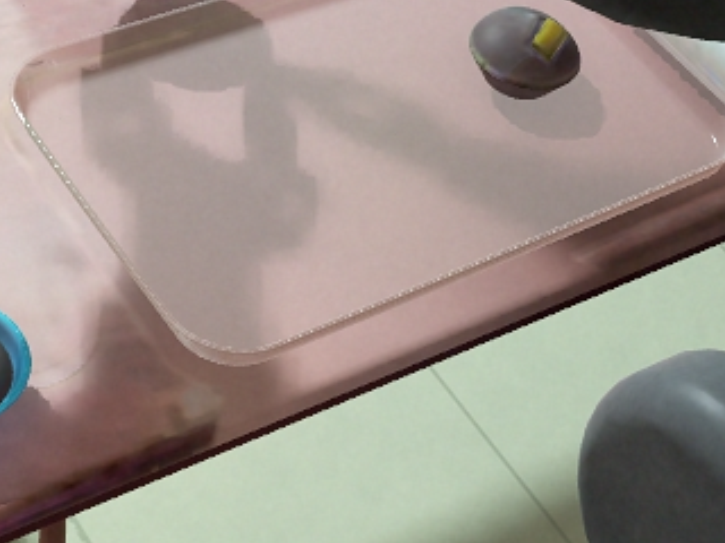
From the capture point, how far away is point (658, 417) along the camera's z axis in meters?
0.67

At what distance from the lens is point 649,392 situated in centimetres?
67.7

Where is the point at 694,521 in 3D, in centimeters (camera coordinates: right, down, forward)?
(12.5, 9.5, 66.7)

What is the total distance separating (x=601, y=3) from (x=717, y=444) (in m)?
0.30

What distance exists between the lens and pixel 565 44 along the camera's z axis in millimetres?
977

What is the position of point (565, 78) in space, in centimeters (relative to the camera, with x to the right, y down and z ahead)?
(11.1, -10.6, 97.1)

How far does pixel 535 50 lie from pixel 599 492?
0.33 meters

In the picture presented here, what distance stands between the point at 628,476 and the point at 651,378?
0.138ft

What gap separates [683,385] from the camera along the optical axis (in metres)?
0.67

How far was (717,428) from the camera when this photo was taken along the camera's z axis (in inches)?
25.51

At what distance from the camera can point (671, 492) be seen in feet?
2.21

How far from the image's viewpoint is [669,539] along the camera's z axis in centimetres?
68.5

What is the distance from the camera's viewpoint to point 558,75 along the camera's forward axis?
96.8cm

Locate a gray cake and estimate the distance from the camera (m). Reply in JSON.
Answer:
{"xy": [531, 66], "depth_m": 0.962}
